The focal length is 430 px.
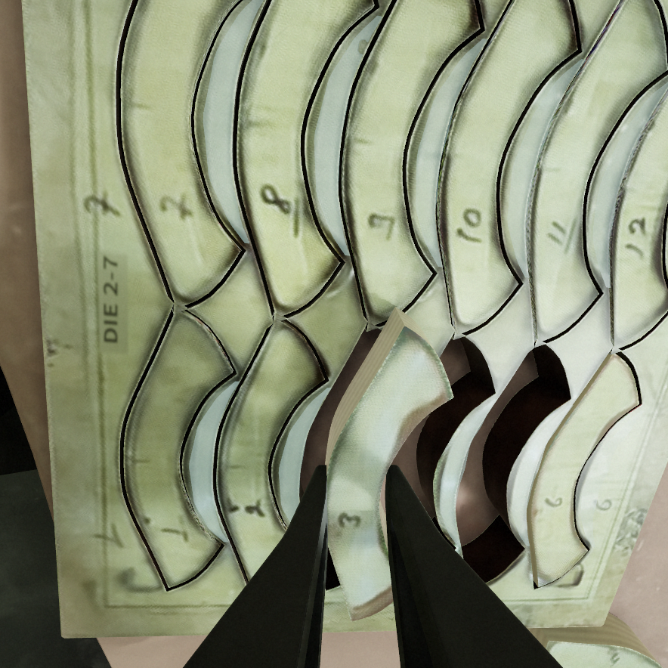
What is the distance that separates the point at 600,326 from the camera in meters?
0.14

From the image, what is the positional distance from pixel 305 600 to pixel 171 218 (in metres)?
0.09

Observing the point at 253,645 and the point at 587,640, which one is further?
the point at 587,640

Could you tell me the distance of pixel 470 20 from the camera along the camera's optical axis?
0.11 m

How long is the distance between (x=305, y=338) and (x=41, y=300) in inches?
2.80

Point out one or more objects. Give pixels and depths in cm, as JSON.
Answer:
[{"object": "curved numbered block", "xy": [395, 399], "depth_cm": 11.4}]

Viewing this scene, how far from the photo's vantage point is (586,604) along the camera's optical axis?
17.5 cm

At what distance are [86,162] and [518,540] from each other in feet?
0.60

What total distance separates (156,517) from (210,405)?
0.04 metres

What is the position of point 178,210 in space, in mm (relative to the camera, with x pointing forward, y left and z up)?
(114, 40, 32)

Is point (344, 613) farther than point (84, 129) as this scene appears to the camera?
Yes

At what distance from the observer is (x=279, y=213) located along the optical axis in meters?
0.12

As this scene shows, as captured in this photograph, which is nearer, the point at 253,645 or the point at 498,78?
the point at 253,645

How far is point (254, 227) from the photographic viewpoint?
0.12 metres

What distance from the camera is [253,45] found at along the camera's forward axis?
106mm

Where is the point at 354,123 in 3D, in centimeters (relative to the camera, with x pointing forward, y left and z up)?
(11.3, -0.5, 5.4)

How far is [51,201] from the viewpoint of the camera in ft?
0.36

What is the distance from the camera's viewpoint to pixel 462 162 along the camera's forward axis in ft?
0.39
